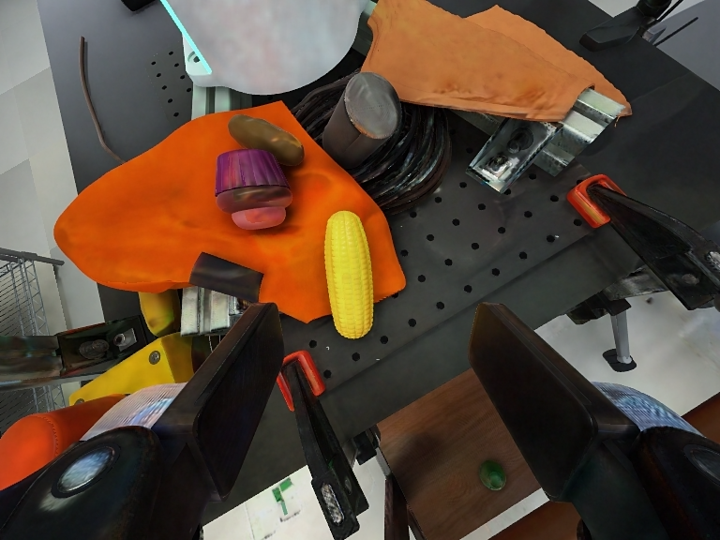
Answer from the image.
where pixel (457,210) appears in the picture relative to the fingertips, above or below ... Above.
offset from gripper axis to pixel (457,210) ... Right: 3.1 in / up: 0.6 in.
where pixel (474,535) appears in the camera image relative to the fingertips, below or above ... Below.
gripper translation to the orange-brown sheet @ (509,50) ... Right: 4.2 in / up: 5.1 in / forward: 6.3 in.
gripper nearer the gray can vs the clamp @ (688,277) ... The gray can.
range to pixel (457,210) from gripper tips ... 6.3 in.
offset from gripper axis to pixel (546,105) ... Right: 4.8 in / up: 3.4 in.
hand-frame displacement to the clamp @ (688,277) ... Right: 7.9 in / down: 0.6 in / forward: 2.7 in.
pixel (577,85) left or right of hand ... Right.
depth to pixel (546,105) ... 6.4 in.
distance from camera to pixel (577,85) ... 6.5 in.
